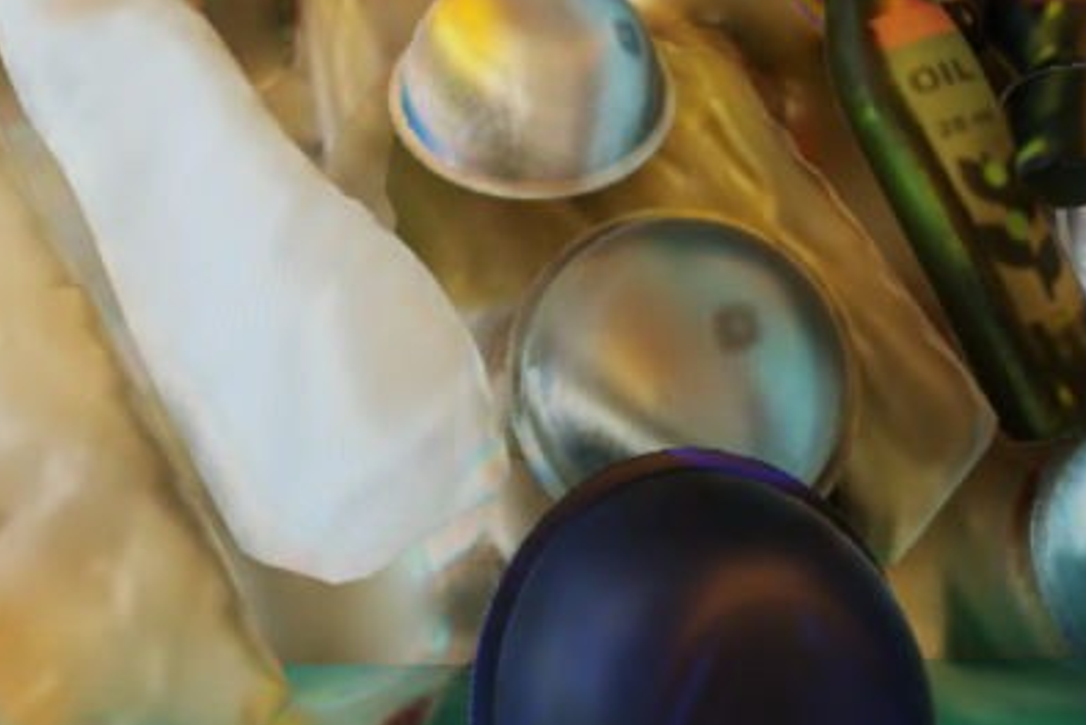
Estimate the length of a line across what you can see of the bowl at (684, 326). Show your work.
True span ≈ 5.9 cm
Edge pixels: (507, 355), (856, 351)
Apparent span = √((856 − 507)² + (355 − 351)²) = 349 px
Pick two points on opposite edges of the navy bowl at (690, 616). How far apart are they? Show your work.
True span ≈ 5.1 cm
Edge pixels: (469, 707), (937, 707)
Apparent span = 937 − 469 = 468 px
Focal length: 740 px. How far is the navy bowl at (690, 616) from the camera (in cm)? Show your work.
Distance = focal length × true span / apparent span = 740 × 5.1 / 468 = 8.1 cm
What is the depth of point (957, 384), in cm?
12.7
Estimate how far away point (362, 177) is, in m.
0.160
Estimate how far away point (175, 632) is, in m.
0.109
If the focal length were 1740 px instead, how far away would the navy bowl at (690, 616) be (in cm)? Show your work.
Distance = focal length × true span / apparent span = 1740 × 5.1 / 468 = 19.0 cm
